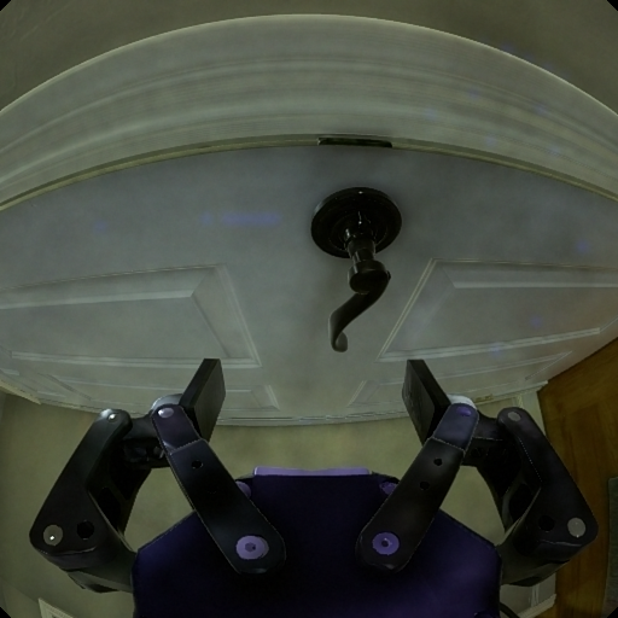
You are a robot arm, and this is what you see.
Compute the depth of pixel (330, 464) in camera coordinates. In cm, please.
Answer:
84.1
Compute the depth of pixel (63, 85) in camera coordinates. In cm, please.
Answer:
7.5
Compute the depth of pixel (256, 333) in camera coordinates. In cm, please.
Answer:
34.4
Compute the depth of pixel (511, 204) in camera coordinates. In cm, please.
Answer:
18.1
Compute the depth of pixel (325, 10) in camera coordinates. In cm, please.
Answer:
7.9
